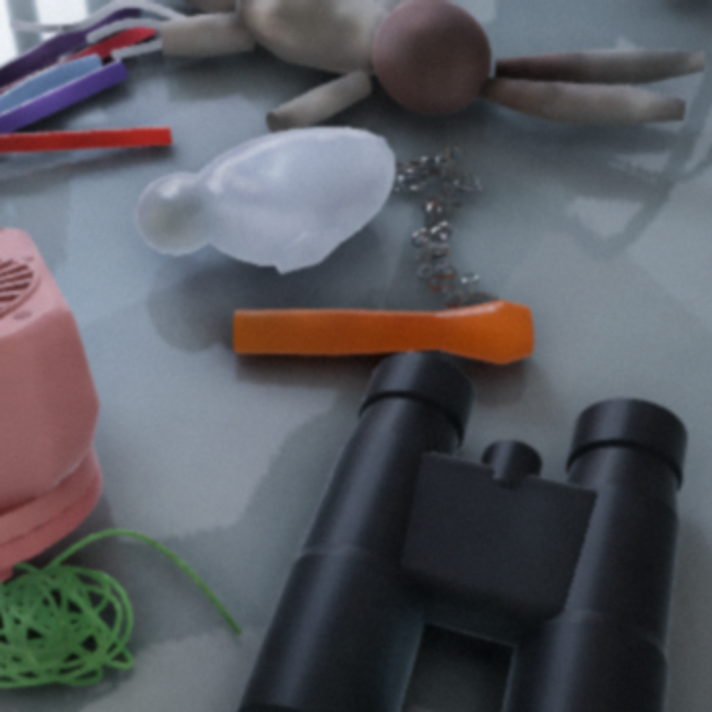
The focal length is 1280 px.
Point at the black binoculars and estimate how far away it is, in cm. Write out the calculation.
Position in the image: (553, 565)
Edge pixels: (298, 555), (668, 625)
Size in the image = √((668 − 298)² + (625 − 555)²) = 377 px
Actual size ≈ 9.3 cm
Depth = focal length × actual size / size in the image = 1280 × 9.3 / 377 = 31.6 cm
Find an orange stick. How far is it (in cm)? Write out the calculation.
Position in the image: (354, 330)
Edge pixels: (233, 332), (533, 332)
Size in the image = 533 − 233 = 300 px
Actual size ≈ 9.3 cm
Depth = focal length × actual size / size in the image = 1280 × 9.3 / 300 = 39.7 cm
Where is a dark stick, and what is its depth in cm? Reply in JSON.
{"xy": [17, 64], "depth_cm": 49.5}
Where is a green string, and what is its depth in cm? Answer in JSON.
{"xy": [27, 596], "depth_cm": 34.5}
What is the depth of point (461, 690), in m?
0.339
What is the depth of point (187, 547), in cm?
36.7
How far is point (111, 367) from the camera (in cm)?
41.0
